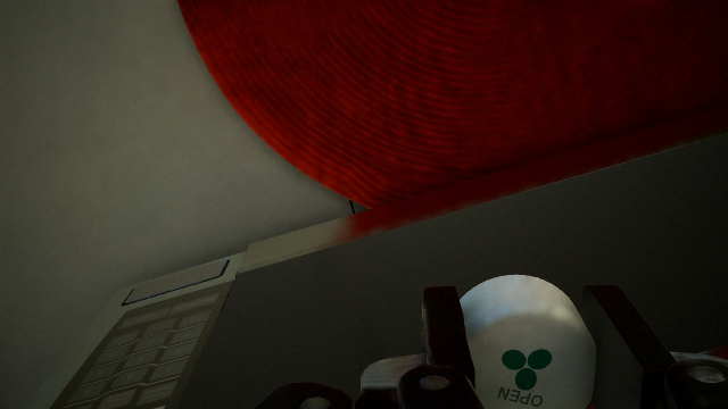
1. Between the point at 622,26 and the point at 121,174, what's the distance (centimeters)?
31.9 cm
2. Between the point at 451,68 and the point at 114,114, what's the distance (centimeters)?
20.9 cm
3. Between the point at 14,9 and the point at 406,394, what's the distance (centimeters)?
44.4 cm
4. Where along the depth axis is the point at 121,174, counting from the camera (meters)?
0.512 m
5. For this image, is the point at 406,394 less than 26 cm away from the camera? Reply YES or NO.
YES
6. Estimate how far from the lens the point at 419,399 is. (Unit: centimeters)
11.9 cm
